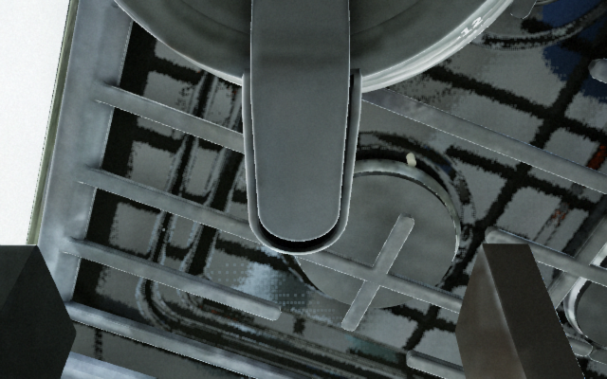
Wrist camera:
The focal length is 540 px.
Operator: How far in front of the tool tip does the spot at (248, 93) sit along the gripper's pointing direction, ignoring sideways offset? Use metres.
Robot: Roughly 0.051 meters ahead of the tips.
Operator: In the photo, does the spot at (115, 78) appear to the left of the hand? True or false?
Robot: True
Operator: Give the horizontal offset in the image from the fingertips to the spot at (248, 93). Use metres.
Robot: Probably 0.006 meters left.
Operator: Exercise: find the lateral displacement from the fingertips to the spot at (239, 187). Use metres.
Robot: It's 0.037 meters left.
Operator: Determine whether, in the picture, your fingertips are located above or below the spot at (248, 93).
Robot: In the picture, the fingertips are below the spot at (248, 93).
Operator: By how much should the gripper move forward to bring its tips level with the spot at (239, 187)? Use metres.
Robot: Roughly 0.222 meters ahead of the tips.
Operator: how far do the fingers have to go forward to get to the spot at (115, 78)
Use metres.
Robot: Something like 0.191 meters.
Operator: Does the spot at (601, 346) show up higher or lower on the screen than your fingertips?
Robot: In the frame, the spot at (601, 346) appears lower than the fingertips.
